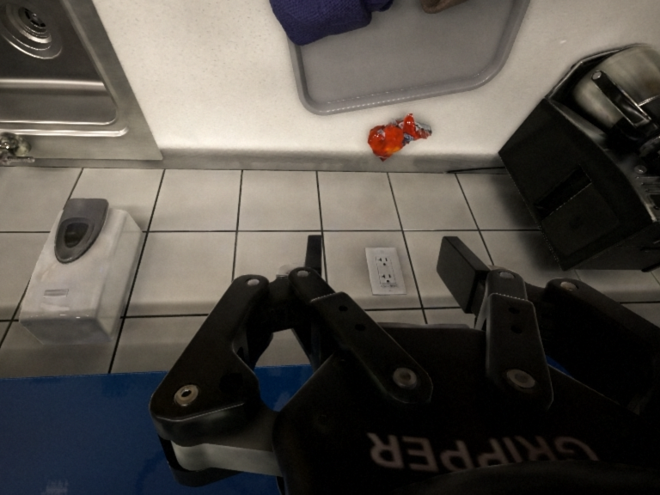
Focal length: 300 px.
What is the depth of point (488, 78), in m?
0.615
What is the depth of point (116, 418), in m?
0.192
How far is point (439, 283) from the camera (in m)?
0.678
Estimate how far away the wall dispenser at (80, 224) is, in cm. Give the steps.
Physical span ~ 14.0 cm
Edge pixels: (65, 264), (91, 198)
Span in pixels = sqrt((91 - 65)**2 + (264 - 198)**2) = 71 px
Depth = focal length * physical span / span in pixels = 300 * 14.0 / 71 = 59.2 cm
